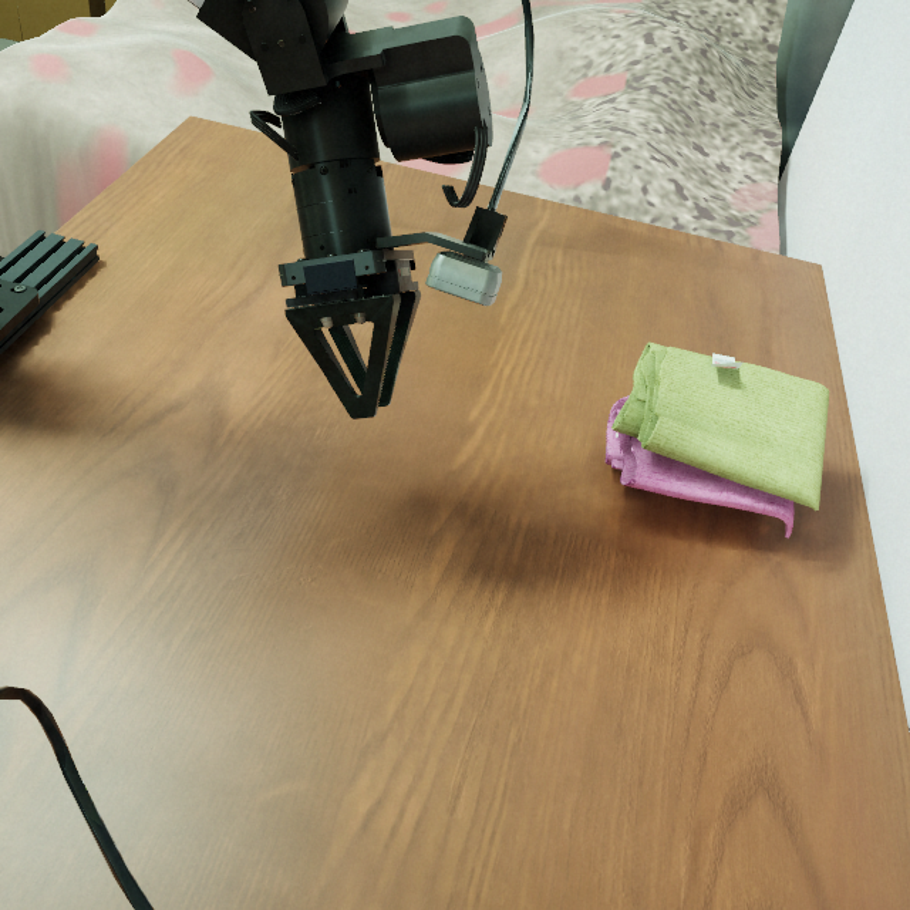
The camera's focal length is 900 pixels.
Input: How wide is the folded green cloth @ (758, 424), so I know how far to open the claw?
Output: 0.157 m
